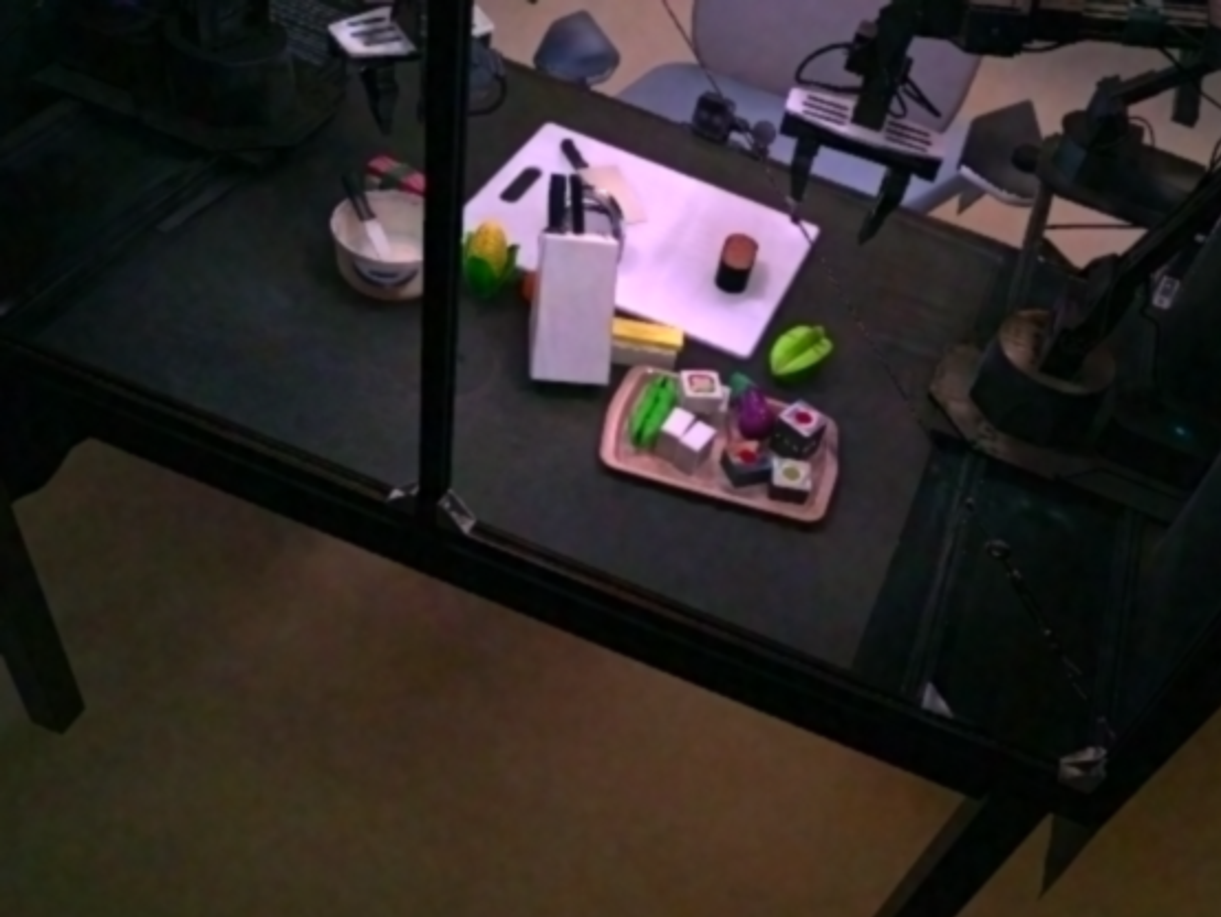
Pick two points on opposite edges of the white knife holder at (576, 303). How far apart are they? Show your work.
Physical size ≈ 7.9 cm
Edges: (531, 305), (614, 312)
Apparent size = √((614 − 531)² + (312 − 305)²) = 83 px
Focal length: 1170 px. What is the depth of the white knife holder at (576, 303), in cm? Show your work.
Depth = focal length × physical size / apparent size = 1170 × 7.9 / 83 = 111.4 cm
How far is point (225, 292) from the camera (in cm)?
114.5
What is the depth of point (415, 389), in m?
1.11
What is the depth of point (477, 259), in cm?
117.0
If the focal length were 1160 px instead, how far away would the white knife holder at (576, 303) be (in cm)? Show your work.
Depth = focal length × physical size / apparent size = 1160 × 7.9 / 83 = 110.4 cm
